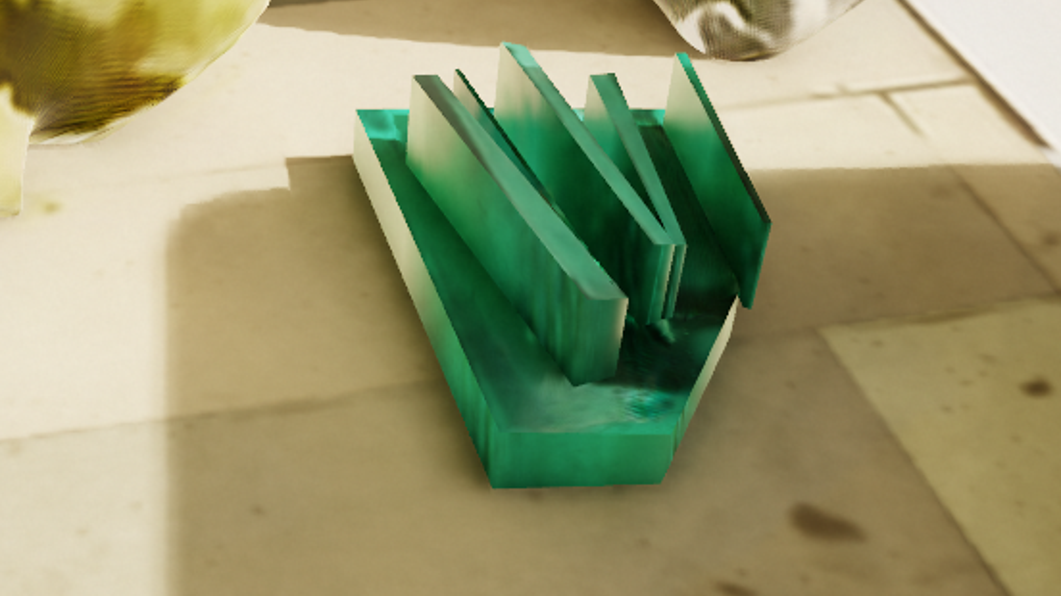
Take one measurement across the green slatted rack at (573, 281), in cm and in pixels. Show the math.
True size ≈ 14.3 cm
Edge pixels: (425, 326), (753, 187)
Size in the image = √((753 − 425)² + (326 − 187)²) = 356 px
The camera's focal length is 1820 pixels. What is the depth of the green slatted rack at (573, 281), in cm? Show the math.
Distance from the camera = focal length × true size ÷ size in the image = 1820 × 14.3 ÷ 356 = 73.1 cm
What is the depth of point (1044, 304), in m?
0.780
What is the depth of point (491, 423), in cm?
68.3
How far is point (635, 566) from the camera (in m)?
0.665
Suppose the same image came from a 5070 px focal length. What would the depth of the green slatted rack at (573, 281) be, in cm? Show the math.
Distance from the camera = focal length × true size ÷ size in the image = 5070 × 14.3 ÷ 356 = 203.7 cm
